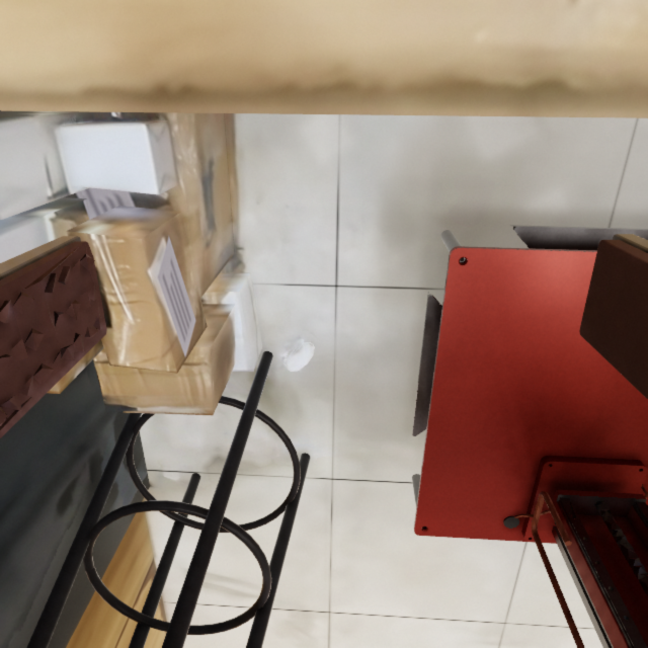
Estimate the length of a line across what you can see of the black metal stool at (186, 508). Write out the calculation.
Real size: about 37.3 cm
Edge pixels: (97, 486), (290, 535)
Apparent size = sqrt((290 - 97)^2 + (535 - 486)^2) = 199 px
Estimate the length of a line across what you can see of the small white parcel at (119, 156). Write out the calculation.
Real size: about 8.1 cm
Edge pixels: (119, 121), (120, 191)
Apparent size = sqrt((120 - 119)^2 + (191 - 121)^2) = 70 px
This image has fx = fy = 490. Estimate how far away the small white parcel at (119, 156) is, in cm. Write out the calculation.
Depth = focal length * real size / apparent size = 490 * 8.1 / 70 = 56.7 cm
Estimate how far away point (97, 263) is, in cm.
58.2
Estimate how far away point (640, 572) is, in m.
0.677
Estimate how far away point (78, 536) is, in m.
0.763
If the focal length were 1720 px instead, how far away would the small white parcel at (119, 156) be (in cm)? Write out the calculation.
Depth = focal length * real size / apparent size = 1720 * 8.1 / 70 = 199.0 cm
